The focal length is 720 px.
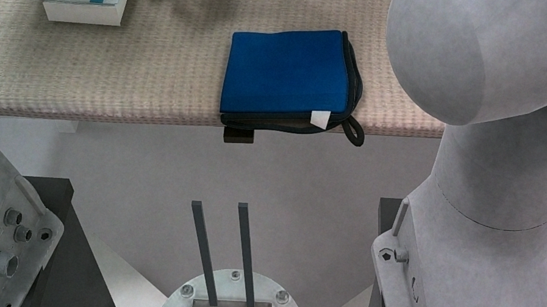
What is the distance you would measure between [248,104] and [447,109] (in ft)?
1.466

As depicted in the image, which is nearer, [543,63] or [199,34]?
[543,63]

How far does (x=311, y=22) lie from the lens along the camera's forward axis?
941mm

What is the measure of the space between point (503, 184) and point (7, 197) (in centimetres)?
43.5

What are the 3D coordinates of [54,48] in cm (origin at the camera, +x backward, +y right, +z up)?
(-91.5, -27.7, 13.3)

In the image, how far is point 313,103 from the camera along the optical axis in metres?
0.833

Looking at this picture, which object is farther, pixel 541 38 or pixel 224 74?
pixel 224 74

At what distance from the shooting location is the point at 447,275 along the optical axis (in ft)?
1.967

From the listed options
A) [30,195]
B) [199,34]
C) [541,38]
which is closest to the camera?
[541,38]

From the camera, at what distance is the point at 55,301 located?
79.0 cm

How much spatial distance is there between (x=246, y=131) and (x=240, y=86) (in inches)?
2.51

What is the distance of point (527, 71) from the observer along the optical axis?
38.5 cm

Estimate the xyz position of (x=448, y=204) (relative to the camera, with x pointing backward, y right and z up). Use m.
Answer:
(-0.586, 0.144, -0.042)

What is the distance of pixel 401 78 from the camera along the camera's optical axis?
0.423m

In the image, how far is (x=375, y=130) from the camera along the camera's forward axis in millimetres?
850

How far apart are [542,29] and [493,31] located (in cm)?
2.7

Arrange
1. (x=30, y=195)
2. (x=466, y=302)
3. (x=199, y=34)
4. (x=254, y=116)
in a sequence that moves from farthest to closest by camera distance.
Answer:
(x=199, y=34), (x=254, y=116), (x=30, y=195), (x=466, y=302)

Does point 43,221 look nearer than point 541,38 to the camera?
No

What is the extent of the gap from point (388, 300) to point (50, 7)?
0.567m

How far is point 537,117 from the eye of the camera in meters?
0.505

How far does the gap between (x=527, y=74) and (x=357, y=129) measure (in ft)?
1.482

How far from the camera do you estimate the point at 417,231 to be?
0.633 m

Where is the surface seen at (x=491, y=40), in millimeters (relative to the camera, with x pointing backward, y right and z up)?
(-374, 115, 59)
